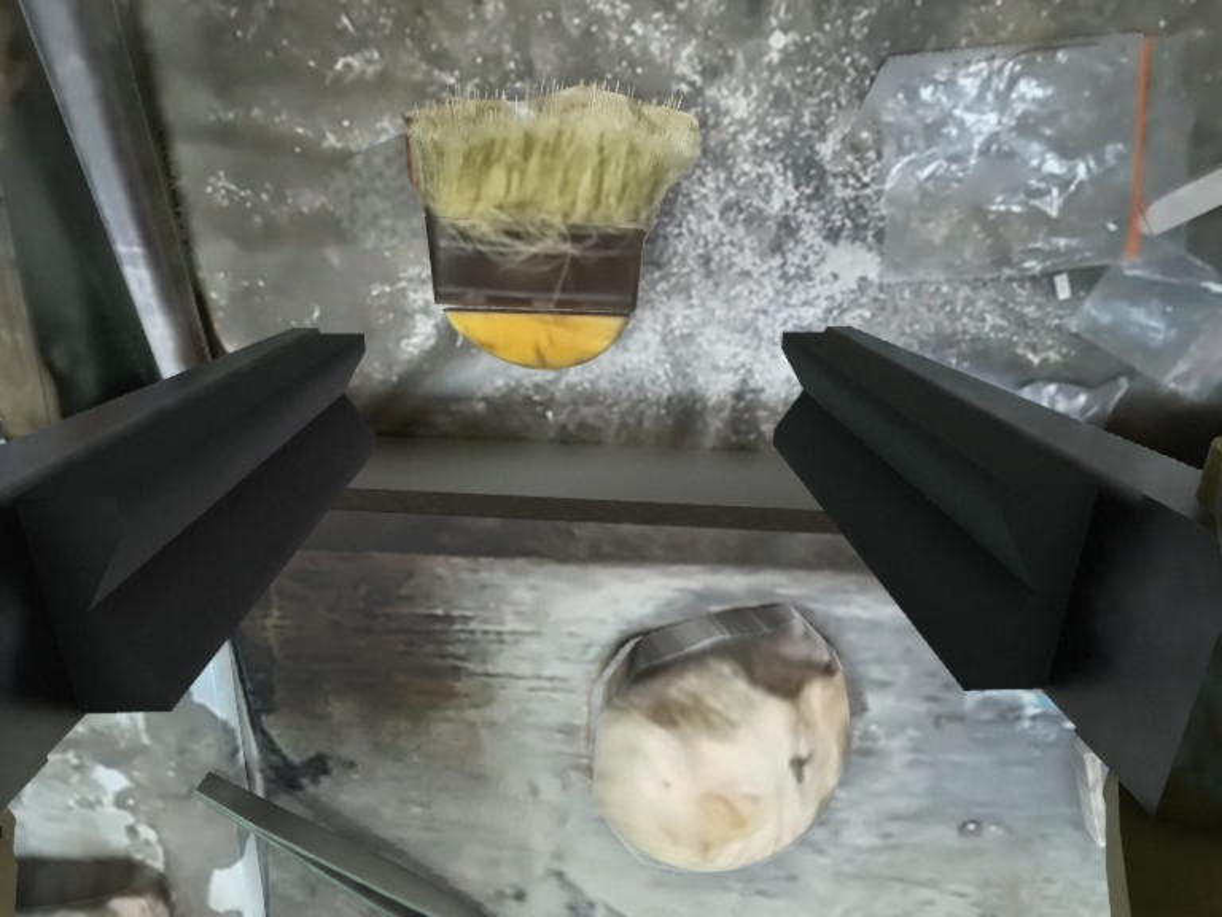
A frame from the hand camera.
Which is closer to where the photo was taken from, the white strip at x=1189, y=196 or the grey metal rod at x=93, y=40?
the grey metal rod
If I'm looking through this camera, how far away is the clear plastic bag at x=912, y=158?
239 mm
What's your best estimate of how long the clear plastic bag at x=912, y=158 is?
100 mm
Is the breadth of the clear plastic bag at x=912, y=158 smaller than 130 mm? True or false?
true
